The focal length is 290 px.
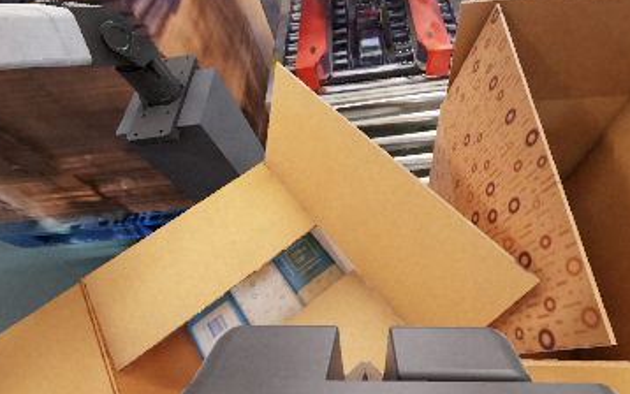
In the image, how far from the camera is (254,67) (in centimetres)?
129.7

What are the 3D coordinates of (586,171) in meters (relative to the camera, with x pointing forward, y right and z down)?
(0.417, 0.459, -0.043)

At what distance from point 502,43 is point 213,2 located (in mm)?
1000

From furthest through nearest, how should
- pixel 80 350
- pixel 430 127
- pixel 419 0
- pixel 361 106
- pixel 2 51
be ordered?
1. pixel 430 127
2. pixel 419 0
3. pixel 361 106
4. pixel 2 51
5. pixel 80 350

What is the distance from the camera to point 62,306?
14.68 inches

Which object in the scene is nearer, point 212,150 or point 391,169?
point 391,169

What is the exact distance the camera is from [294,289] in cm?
47.8

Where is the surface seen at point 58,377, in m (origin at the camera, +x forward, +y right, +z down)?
(0.325, -0.248, 0.185)

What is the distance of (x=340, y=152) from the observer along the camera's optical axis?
0.286m

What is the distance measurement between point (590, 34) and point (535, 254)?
11.51 inches

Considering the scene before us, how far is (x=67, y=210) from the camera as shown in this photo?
143.2cm

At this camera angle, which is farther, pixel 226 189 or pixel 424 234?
pixel 226 189

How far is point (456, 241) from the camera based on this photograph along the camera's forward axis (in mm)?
196

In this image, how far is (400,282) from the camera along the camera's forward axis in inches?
9.88

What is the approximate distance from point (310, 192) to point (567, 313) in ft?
0.859

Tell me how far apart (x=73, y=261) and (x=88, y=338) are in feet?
4.676

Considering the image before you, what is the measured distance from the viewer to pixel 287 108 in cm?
34.6
